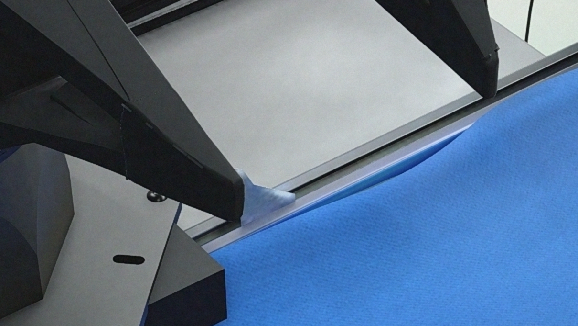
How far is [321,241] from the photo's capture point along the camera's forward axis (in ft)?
2.984

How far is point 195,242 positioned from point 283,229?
0.054 m

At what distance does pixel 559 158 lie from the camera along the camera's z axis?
96.3cm

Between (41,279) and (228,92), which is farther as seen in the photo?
(228,92)

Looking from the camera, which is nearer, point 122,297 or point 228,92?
point 122,297

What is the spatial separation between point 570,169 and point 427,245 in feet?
0.269

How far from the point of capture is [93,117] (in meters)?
0.525

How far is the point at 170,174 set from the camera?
506mm

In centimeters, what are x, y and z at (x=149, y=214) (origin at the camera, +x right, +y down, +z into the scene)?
(-5.5, 2.0, 87.8)

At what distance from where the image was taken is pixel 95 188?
0.892 meters

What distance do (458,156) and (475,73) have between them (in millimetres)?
417

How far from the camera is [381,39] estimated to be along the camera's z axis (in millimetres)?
1050

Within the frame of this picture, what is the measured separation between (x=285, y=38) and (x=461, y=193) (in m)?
0.154

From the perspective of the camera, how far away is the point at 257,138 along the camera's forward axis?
3.252 feet

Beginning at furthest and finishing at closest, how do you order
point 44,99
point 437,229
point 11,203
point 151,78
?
point 437,229, point 11,203, point 44,99, point 151,78

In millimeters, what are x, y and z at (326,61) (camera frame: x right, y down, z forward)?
(18, -47, 1037)

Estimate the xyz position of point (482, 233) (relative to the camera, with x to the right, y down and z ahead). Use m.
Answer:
(0.080, 0.029, 0.927)

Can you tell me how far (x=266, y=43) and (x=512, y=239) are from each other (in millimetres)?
182

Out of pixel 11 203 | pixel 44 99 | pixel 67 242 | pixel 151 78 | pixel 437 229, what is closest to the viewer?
pixel 151 78

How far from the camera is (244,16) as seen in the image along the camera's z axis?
1.068 metres

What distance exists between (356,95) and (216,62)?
0.230 feet

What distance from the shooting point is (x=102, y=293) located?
84.0cm

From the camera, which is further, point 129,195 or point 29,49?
point 129,195
